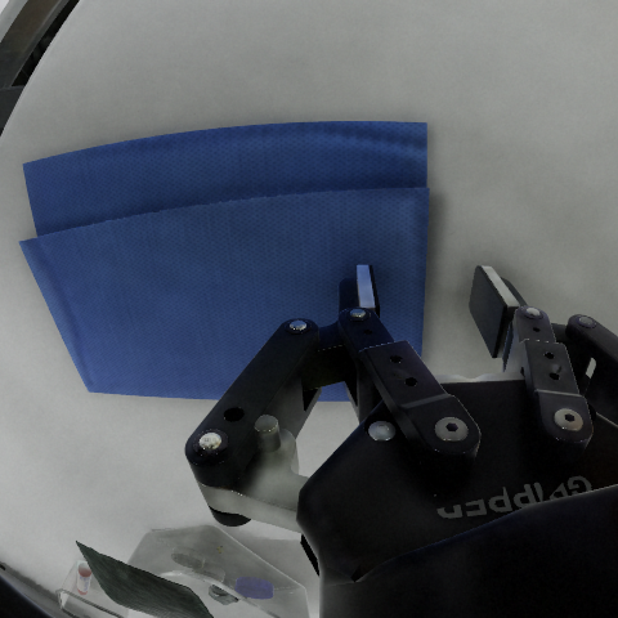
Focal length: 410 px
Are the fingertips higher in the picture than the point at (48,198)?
no

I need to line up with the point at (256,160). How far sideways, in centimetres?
left 6.7

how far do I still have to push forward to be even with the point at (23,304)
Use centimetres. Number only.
1.4

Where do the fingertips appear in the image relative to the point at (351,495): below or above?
above

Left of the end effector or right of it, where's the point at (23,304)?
left

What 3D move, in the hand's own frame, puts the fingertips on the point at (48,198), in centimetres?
left 17.6, then up 4.6, then forward 1.1

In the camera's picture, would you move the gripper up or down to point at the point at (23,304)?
down

